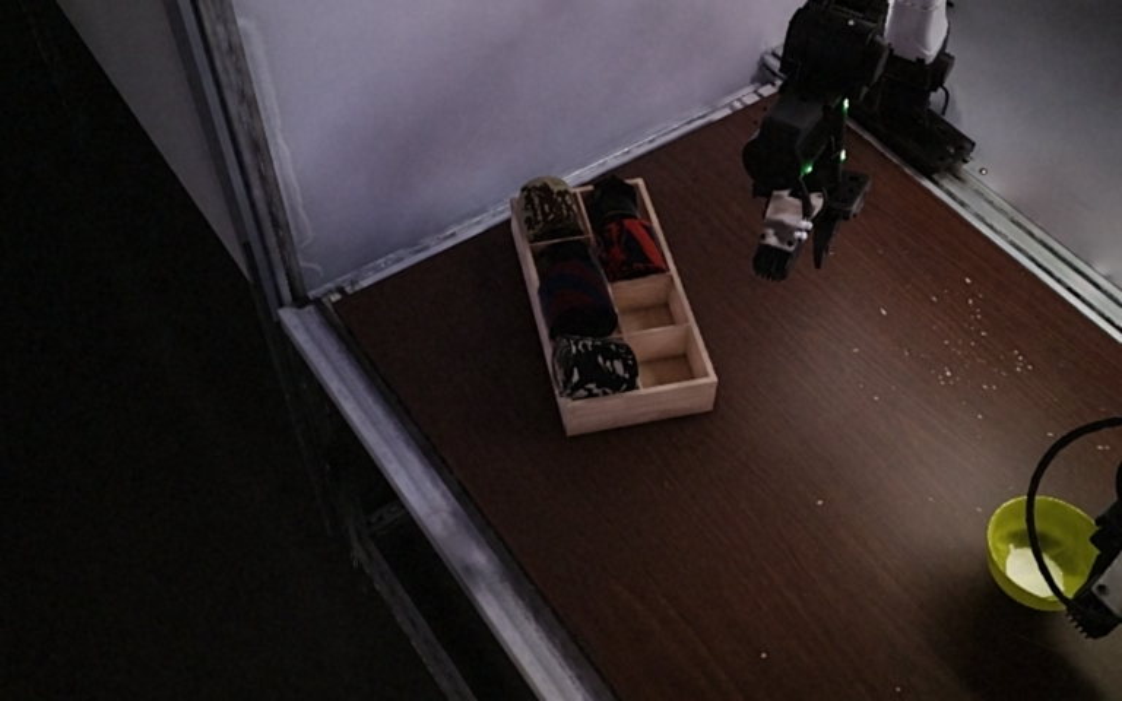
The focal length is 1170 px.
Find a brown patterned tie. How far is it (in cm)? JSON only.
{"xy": [544, 196], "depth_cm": 133.0}
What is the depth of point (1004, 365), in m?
1.292
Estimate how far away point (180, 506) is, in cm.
205.3
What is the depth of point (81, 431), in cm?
215.0
